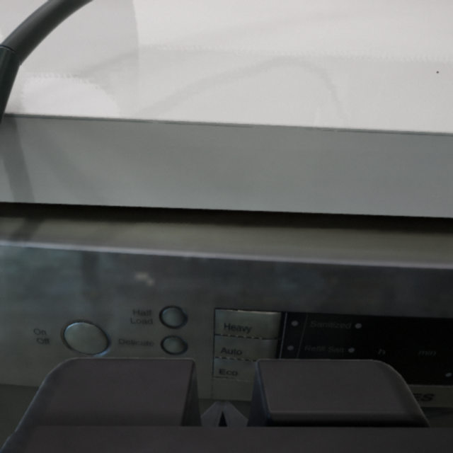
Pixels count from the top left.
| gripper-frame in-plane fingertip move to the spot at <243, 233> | right: 1cm, up: 6cm |
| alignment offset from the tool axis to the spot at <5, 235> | left: 9cm, up: 7cm |
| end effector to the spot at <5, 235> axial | 3cm |
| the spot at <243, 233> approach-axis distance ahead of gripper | 4cm |
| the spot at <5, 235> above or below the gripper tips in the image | above |
